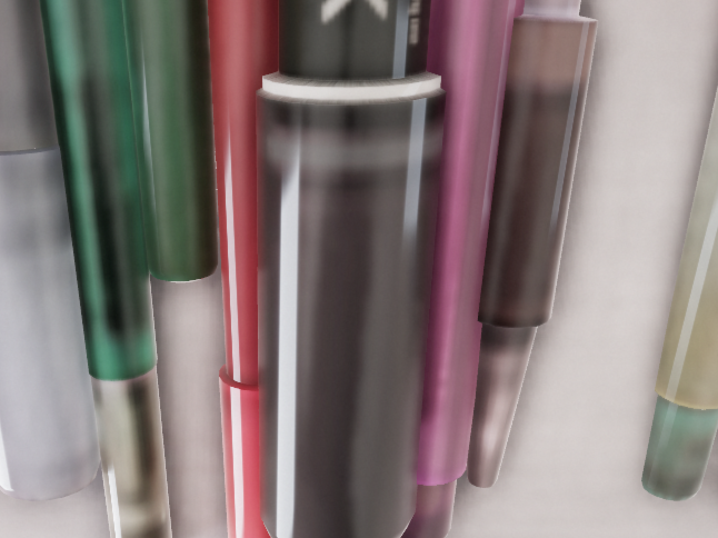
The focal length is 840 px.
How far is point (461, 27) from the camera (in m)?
0.08
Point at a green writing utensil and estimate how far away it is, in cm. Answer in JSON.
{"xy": [130, 478], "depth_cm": 10.0}
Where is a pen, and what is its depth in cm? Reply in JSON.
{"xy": [560, 91], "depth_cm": 8.3}
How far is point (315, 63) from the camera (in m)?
0.08
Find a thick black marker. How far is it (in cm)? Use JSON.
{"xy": [333, 328], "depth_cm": 8.4}
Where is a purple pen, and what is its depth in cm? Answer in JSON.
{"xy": [467, 26], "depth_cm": 8.1}
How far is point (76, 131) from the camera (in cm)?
8.6
